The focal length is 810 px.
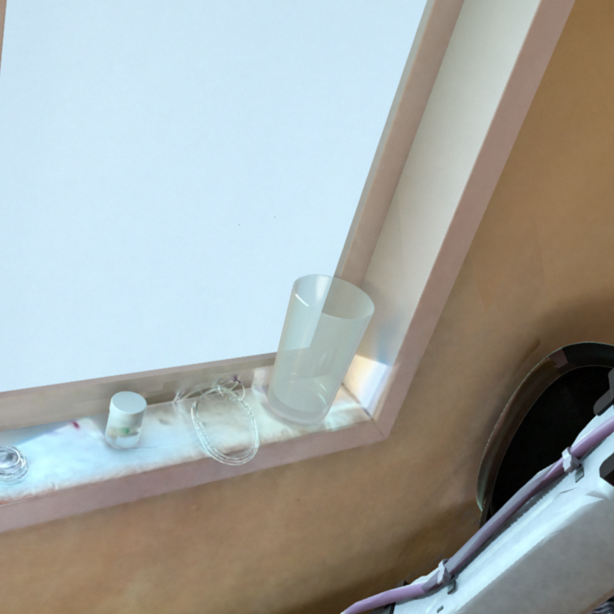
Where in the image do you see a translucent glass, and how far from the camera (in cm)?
(324, 362), 65.6 cm

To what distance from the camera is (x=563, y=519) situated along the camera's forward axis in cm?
36.3

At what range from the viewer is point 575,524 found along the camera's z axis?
0.36m

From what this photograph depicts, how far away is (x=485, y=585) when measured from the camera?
1.284 ft

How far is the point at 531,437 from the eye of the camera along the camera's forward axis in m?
0.88

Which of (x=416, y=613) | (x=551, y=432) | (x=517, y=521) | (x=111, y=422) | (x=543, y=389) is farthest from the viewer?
(x=551, y=432)

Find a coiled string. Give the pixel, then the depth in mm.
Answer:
(237, 400), 674 mm

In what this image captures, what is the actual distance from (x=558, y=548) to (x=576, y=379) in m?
0.50

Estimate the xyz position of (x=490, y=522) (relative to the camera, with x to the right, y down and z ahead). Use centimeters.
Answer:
(9.1, 10.7, 39.8)

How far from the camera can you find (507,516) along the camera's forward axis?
1.288 feet

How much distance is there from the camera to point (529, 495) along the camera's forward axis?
38.4cm

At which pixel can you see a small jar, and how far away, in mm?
(124, 425), 594 mm

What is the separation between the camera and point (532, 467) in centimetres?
89.9

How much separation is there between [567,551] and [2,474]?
370 millimetres

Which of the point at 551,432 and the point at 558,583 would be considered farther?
the point at 551,432

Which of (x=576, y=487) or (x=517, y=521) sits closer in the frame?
(x=576, y=487)

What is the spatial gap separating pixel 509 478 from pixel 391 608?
0.48 meters

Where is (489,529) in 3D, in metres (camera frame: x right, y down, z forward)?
(0.090, 0.110, 0.399)

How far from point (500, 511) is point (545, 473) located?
32 millimetres

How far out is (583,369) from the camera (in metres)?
0.83
